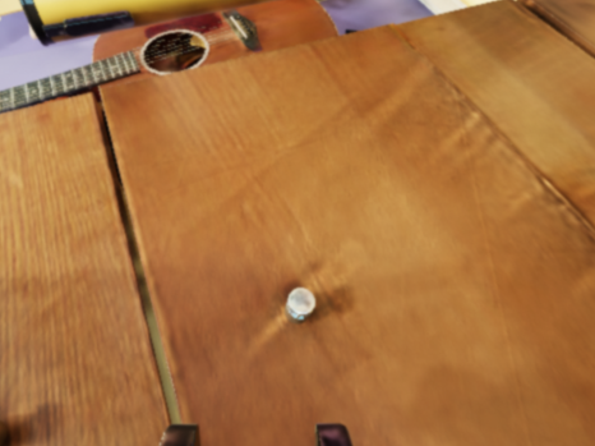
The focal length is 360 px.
[INFO] true distance the surface at (198, 189) to the surface at (273, 113): 7.2cm
[INFO] farther from lens, the surface at (268, 84) or the surface at (9, 187): the surface at (268, 84)
[INFO] the surface at (276, 26) distance from lens: 63.8cm
